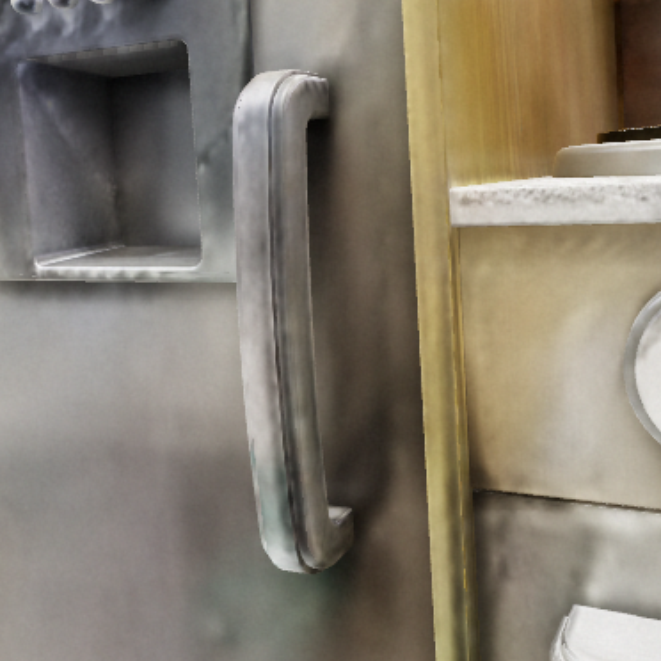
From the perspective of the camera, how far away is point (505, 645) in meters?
0.26

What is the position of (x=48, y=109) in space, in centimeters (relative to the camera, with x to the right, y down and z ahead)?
(-11.4, -9.2, 32.0)

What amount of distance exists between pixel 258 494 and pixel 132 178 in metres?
0.17

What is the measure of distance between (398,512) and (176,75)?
0.661 ft

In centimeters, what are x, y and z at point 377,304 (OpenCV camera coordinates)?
(1.6, -0.9, 25.4)

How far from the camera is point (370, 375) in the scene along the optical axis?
26.1 cm

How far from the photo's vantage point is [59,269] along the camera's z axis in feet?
1.03

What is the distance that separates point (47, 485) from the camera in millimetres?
347

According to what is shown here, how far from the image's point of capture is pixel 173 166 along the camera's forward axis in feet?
1.10

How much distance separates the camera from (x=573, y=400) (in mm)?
227

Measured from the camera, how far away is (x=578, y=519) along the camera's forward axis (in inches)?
9.30

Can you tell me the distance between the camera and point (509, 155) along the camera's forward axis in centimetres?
28.3

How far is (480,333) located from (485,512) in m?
0.06

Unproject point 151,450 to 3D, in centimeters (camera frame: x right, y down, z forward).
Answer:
(-6.7, 4.4, 31.5)

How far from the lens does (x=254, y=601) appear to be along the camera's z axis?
1.001 feet
